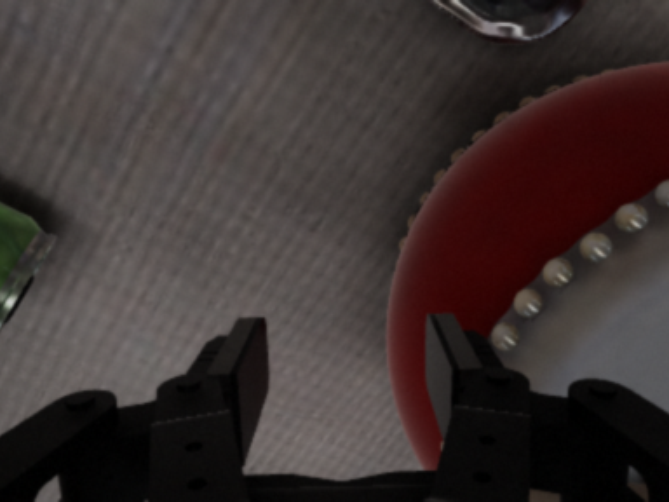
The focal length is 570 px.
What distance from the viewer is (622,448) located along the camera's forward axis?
0.302ft

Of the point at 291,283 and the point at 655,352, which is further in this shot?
the point at 291,283

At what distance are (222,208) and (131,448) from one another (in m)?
0.180

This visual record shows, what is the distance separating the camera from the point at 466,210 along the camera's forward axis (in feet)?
0.685

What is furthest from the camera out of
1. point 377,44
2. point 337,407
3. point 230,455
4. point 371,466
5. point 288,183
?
point 371,466

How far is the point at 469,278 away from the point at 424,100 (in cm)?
10.2

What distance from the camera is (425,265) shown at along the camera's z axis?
21.9 cm

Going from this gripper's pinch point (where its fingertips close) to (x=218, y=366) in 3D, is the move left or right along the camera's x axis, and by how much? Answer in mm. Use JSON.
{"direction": "left", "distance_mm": 28}

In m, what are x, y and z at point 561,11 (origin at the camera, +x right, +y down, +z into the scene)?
(0.093, -0.098, 0.231)

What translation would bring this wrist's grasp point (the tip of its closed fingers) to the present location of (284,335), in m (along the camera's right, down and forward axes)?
(-0.030, 0.018, 0.164)

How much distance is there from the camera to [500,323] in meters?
0.180

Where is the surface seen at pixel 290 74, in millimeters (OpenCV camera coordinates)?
(-19, -77, 250)

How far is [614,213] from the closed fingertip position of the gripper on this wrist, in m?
0.091

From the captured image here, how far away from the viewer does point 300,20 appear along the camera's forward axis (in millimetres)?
240

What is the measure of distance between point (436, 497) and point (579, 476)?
48 millimetres

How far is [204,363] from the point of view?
0.136 metres

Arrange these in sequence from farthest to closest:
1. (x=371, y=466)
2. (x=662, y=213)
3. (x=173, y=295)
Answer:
(x=371, y=466) > (x=173, y=295) > (x=662, y=213)

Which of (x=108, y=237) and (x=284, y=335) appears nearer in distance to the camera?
(x=108, y=237)

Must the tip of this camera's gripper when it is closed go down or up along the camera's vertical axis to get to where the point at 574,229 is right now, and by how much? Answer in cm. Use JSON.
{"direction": "up", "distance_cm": 3.5}

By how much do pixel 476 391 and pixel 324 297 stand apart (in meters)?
0.203

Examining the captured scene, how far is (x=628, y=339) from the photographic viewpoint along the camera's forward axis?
0.171 meters

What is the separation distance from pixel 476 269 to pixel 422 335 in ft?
0.117

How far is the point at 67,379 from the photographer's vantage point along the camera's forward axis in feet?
1.037

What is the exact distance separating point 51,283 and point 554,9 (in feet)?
0.857

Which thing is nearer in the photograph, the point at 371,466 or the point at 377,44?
the point at 377,44

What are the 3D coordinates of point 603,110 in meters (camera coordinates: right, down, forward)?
(0.092, -0.048, 0.193)

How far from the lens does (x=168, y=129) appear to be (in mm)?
256
